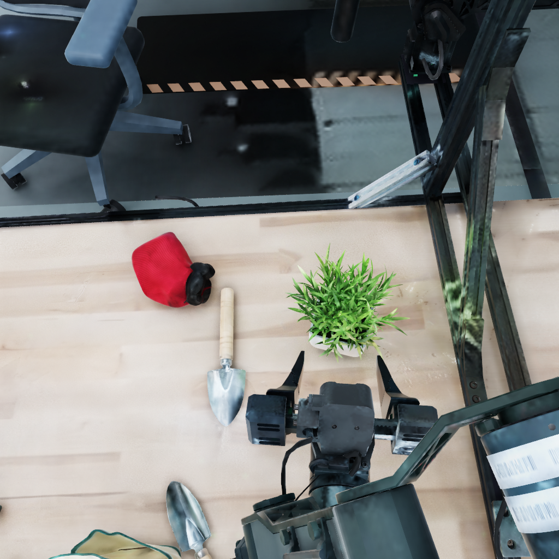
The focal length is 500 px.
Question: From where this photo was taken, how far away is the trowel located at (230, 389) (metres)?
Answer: Roughly 0.603 meters from the viewpoint.

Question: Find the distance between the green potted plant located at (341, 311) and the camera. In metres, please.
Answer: About 0.513 meters.

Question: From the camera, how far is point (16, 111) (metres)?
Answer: I'd say 1.432 meters.

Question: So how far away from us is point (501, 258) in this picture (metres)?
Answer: It's 0.674 meters away.

